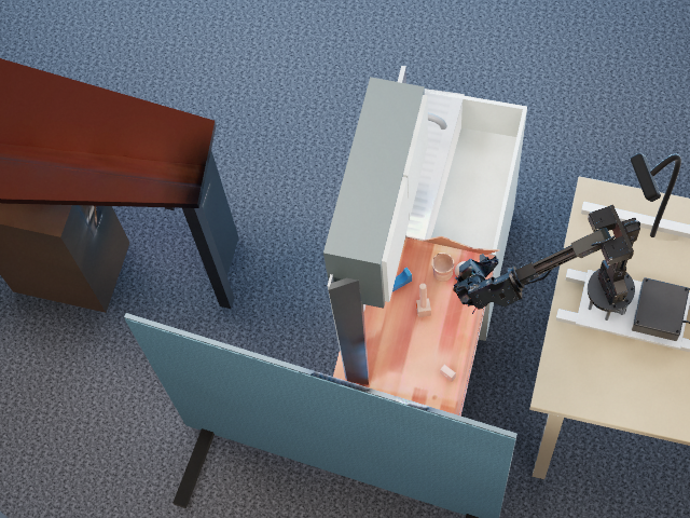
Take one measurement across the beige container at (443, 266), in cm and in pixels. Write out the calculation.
Actual size ≈ 6.3 cm
Edge pixels: (443, 252), (443, 281)
Size in the image = 281 - 252 = 29 px
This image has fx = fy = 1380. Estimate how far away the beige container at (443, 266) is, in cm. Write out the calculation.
Depth = focal length * actual size / size in the image = 1380 * 6.3 / 29 = 299.8 cm
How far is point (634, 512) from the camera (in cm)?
319.5
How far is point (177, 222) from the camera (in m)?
3.551
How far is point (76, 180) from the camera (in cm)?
290.4
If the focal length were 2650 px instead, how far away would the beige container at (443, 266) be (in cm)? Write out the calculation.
Depth = focal length * actual size / size in the image = 2650 * 6.3 / 29 = 575.7 cm
